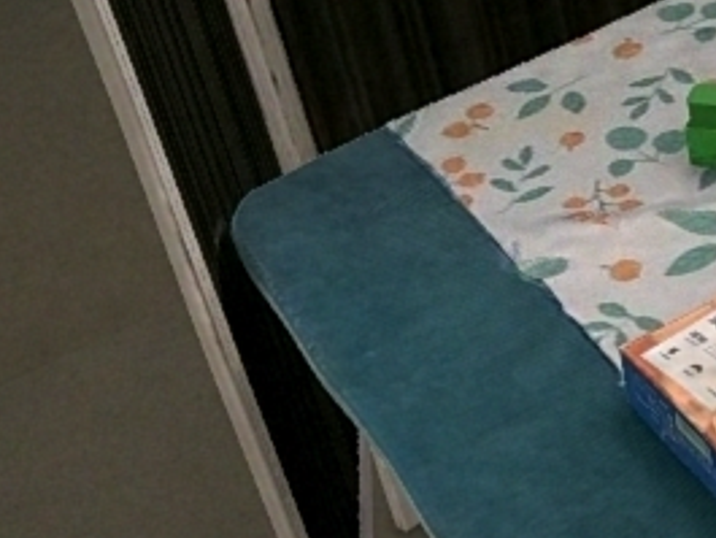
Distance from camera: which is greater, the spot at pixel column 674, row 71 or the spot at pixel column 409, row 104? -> the spot at pixel column 409, row 104
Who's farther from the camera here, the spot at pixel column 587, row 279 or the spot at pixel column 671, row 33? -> the spot at pixel column 671, row 33
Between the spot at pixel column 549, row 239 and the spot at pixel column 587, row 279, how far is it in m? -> 0.06 m
